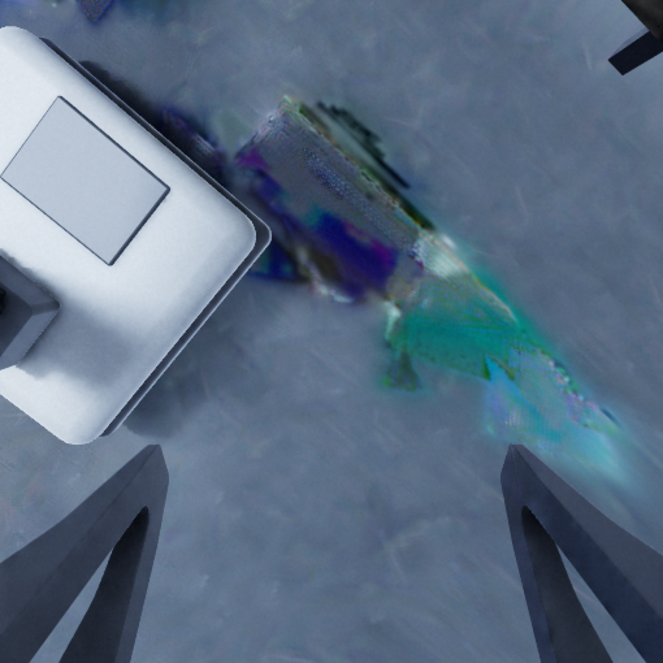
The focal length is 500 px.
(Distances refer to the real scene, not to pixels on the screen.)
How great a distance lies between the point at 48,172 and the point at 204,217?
22.9 cm

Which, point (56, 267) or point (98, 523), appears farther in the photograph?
point (56, 267)

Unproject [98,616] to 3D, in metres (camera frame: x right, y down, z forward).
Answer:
(-0.051, 0.062, 0.107)

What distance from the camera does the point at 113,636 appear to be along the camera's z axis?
10.5 cm

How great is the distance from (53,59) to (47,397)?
0.50 metres

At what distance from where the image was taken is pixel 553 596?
11.0 centimetres

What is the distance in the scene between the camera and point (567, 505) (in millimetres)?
99

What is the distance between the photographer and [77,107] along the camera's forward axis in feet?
2.32

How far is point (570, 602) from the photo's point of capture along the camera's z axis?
0.11 metres

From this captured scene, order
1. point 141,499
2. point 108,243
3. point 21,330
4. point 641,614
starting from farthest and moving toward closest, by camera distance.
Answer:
point 108,243, point 21,330, point 141,499, point 641,614

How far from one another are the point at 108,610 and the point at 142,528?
0.057ft

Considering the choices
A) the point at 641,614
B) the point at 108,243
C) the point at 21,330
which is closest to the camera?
the point at 641,614

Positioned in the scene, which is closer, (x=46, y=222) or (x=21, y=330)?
(x=21, y=330)

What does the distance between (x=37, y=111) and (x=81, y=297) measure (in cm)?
26.9

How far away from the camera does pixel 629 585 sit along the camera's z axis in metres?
0.08

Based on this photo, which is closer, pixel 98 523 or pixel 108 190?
pixel 98 523

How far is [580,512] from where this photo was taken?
96 millimetres

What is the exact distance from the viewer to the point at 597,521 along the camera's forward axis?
0.09 meters

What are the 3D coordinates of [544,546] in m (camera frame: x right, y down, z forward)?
(0.049, 0.050, 0.115)

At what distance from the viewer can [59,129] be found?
70.4cm

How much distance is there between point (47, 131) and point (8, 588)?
2.590 ft

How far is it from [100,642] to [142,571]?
0.01 metres

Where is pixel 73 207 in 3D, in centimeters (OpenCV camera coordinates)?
(-37.6, -18.1, 72.1)
